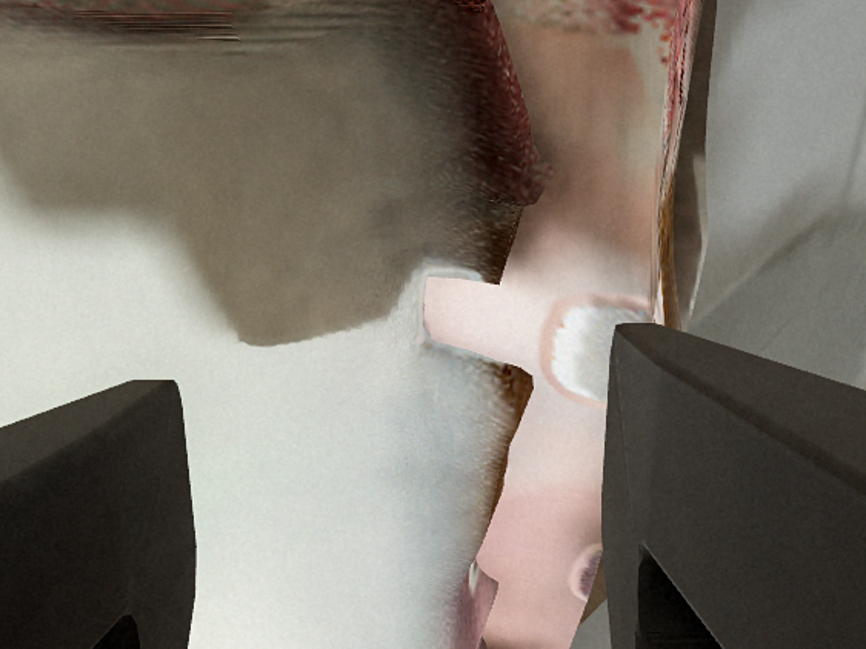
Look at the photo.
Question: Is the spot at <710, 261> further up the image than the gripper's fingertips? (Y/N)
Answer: Y.

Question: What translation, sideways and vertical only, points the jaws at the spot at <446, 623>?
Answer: Correction is 0.3 cm to the right and 4.7 cm down.

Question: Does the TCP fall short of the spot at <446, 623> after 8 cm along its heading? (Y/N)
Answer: N

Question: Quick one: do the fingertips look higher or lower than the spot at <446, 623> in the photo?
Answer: In the photo, the fingertips appear higher than the spot at <446, 623>.

